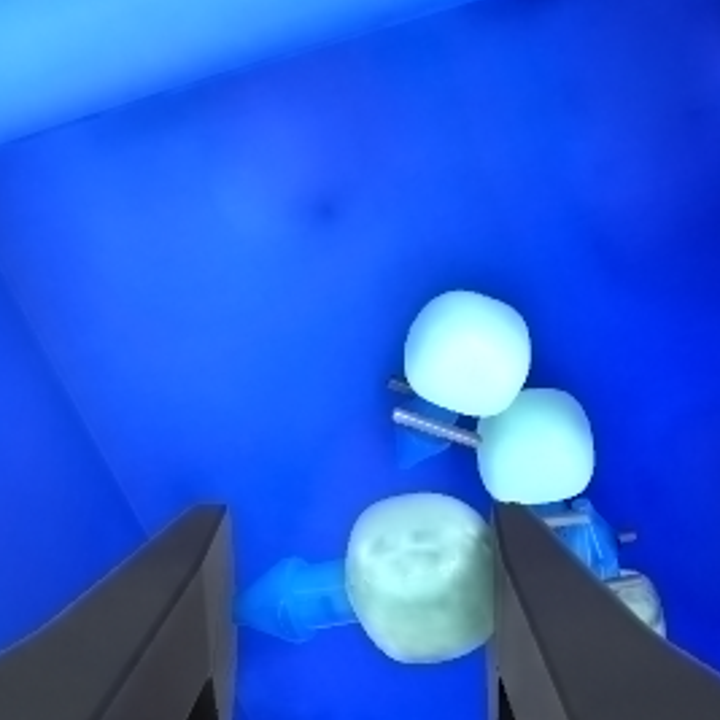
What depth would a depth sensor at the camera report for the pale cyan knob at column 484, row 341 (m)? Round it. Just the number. 0.16
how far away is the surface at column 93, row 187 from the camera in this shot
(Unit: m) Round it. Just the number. 0.17
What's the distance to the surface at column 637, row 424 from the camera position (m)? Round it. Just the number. 0.18
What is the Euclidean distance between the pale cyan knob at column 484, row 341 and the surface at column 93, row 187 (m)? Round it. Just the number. 0.04
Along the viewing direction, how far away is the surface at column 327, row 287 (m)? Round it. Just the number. 0.17
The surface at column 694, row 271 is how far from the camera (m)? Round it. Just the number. 0.17
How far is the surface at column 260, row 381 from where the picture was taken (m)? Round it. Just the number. 0.18
